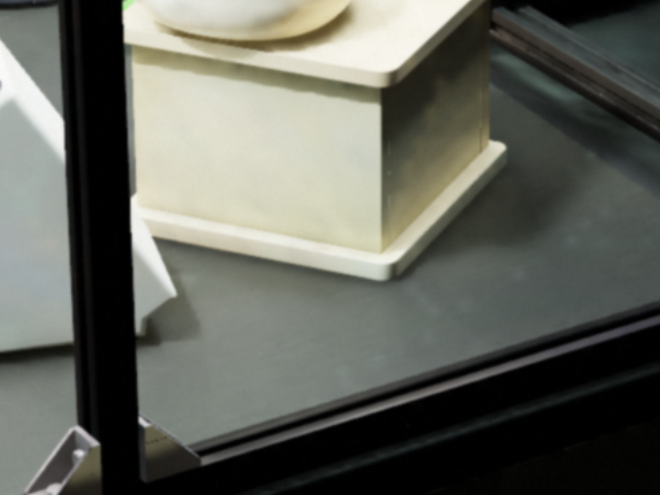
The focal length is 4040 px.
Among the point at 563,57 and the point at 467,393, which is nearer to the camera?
the point at 467,393

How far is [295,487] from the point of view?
5.785ft

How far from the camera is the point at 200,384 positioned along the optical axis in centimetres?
184.4

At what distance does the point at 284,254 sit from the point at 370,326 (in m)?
0.077

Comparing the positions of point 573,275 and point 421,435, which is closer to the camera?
point 421,435

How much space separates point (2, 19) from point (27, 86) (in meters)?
0.372

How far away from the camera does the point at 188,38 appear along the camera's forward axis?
75.65 inches

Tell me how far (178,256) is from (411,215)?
4.53 inches

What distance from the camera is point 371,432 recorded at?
70.53 inches

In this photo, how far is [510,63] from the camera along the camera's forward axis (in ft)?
7.101

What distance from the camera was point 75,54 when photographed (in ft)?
5.344

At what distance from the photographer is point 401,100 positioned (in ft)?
6.310

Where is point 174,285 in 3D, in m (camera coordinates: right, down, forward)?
(-0.074, 0.018, 1.932)

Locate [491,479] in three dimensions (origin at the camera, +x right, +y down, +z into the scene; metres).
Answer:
(0.074, 0.107, 1.863)

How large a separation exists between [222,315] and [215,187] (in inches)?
3.26

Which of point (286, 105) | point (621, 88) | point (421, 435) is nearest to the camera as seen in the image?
point (421, 435)

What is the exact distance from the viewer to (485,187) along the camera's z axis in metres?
2.026

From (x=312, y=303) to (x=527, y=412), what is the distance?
0.469 feet

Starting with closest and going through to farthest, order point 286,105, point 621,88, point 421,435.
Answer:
point 421,435
point 286,105
point 621,88

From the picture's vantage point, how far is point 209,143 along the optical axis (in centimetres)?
195.1

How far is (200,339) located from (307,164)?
10.8 cm

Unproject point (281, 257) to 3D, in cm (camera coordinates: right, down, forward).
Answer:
(-2.3, 0.5, 195.1)
